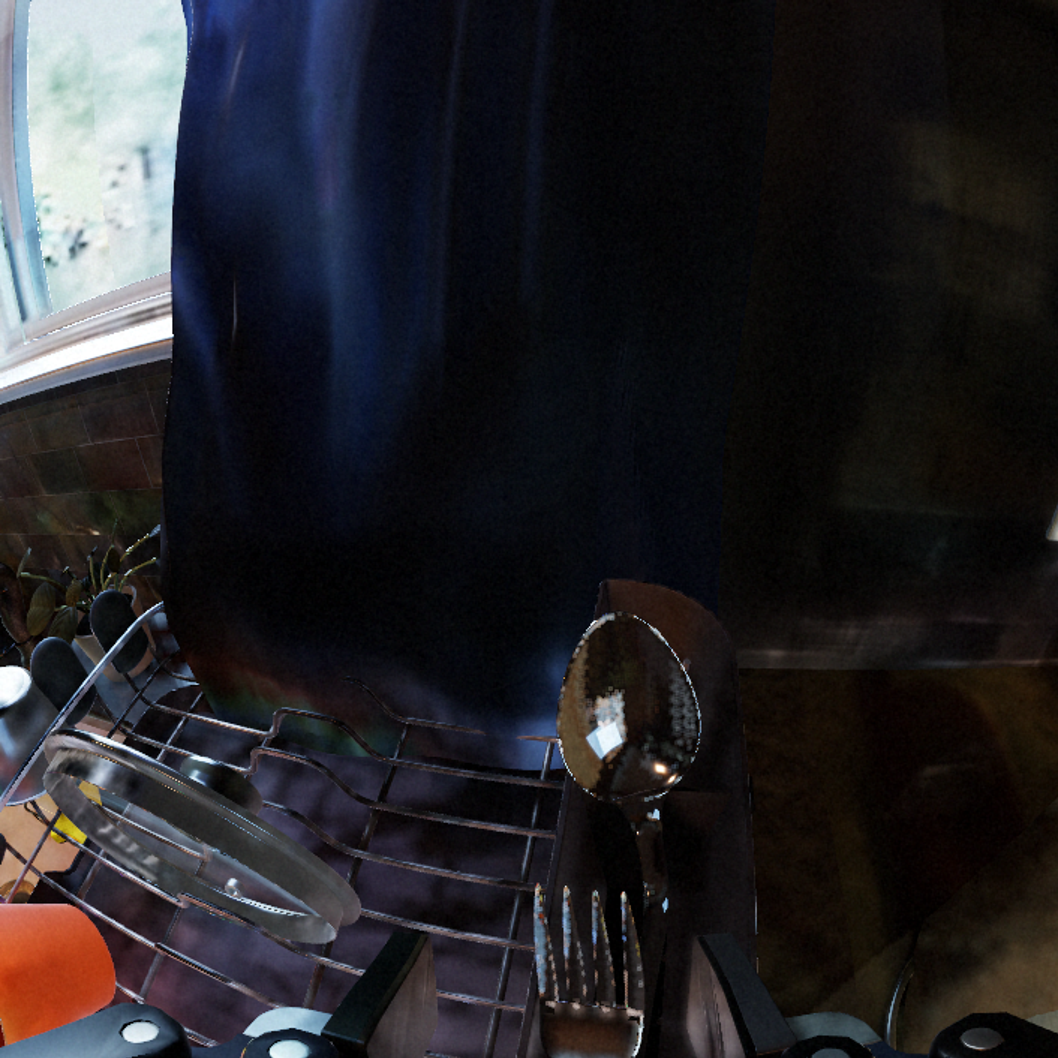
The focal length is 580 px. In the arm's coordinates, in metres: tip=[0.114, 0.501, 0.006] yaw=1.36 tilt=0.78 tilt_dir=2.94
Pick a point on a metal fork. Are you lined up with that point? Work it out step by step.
Metal fork: at (576, 1027)
Going straight down, the gripper lands at: (569, 1016)
Error right in the picture ≈ 0.002 m
Error up in the picture ≈ -0.003 m
Picture right, in the arm's axes = (cos(yaw), sin(yaw)) = (cos(1.36), sin(1.36)) = (0.209, 0.978)
Picture up, in the arm's axes = (-sin(yaw), cos(yaw)) = (-0.978, 0.209)
Move = error right × picture right + error up × picture up = 0.002 × (0.209, 0.978) + (-0.003) × (-0.978, 0.209) = (0.003, 0.001) m
Target = tip + move = (0.114, 0.501) + (0.003, 0.001) = (0.117, 0.502) m
Distance to move = √(0.003² + 0.001²) = 0.003 m
Lined up (within 0.02 m)? 0.003 < 0.02, so yes
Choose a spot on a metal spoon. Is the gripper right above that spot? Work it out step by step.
Metal spoon: at (637, 751)
Going straight down, the gripper lands at: (569, 1016)
Error right in the picture ≈ 0.023 m
Error up in the picture ≈ 0.089 m
Picture right, in the arm's axes = (cos(yaw), sin(yaw)) = (cos(1.36), sin(1.36)) = (0.209, 0.978)
Picture up, in the arm's axes = (-sin(yaw), cos(yaw)) = (-0.978, 0.209)
Move = error right × picture right + error up × picture up = 0.023 × (0.209, 0.978) + 0.089 × (-0.978, 0.209) = (-0.082, 0.041) m
Target = tip + move = (0.114, 0.501) + (-0.082, 0.041) = (0.032, 0.542) m
Distance to move = √((-0.082)² + 0.041²) = 0.092 m
Lined up (within 0.02 m)? 0.092 ≥ 0.02, so no
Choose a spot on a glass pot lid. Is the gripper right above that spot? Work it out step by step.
Glass pot lid: at (170, 839)
Going straight down, the gripper lands at: (569, 1016)
Error right in the picture ≈ -0.199 m
Error up in the picture ≈ 0.067 m
Picture right, in the arm's axes = (cos(yaw), sin(yaw)) = (cos(1.36), sin(1.36)) = (0.209, 0.978)
Picture up, in the arm's axes = (-sin(yaw), cos(yaw)) = (-0.978, 0.209)
Move = error right × picture right + error up × picture up = -0.199 × (0.209, 0.978) + 0.067 × (-0.978, 0.209) = (-0.107, -0.181) m
Target = tip + move = (0.114, 0.501) + (-0.107, -0.181) = (0.007, 0.320) m
Distance to move = √((-0.107)² + (-0.181)²) = 0.210 m
Lined up (within 0.02 m)? 0.210 ≥ 0.02, so no
